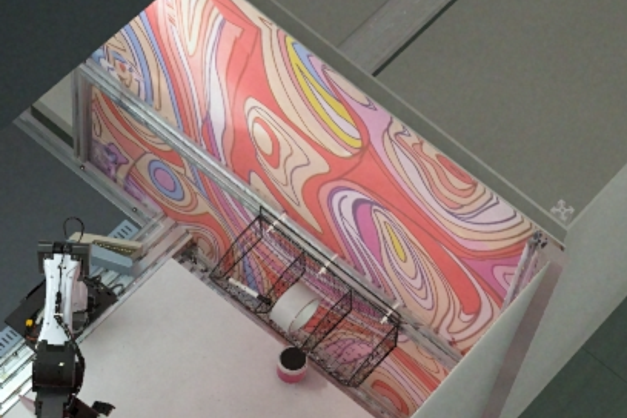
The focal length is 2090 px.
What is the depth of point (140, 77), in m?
4.008
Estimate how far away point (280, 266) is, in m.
4.078
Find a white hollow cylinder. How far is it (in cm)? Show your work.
Pixel: (292, 312)
Edges: (279, 326), (311, 289)
Apparent span = √((311 - 279)² + (326 - 289)²) = 49 px
Physical span ≈ 9.2 cm
Distance = focal length · physical span / apparent span = 2090 · 9.2 / 49 = 392.4 cm
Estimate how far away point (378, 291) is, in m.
3.968
